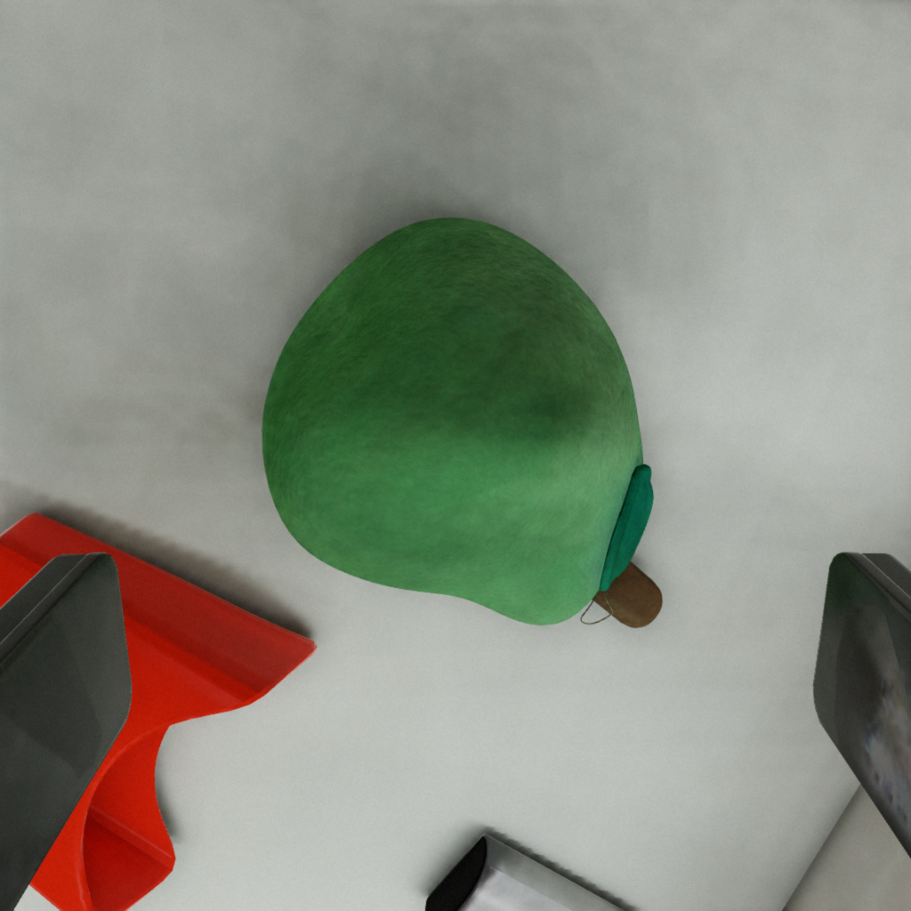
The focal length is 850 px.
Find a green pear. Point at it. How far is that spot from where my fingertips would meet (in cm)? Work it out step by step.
Where the fingertips would meet: at (473, 588), depth ≈ 11.2 cm
Green pear: at (522, 439), depth ≈ 12.5 cm
Ahead = object depth - fingertip depth = 12.5 - 11.2 = 1.3 cm
Right of the fingertips ≈ 0.8 cm
Down from the fingertips ≈ -2.0 cm
Straight-line distance = √(ahead² + right² + down²) = √(1.3² + 0.8² + (-2.0)²) = 2.5 cm
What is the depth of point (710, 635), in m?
0.20
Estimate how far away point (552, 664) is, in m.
0.20
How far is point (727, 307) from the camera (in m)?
0.18
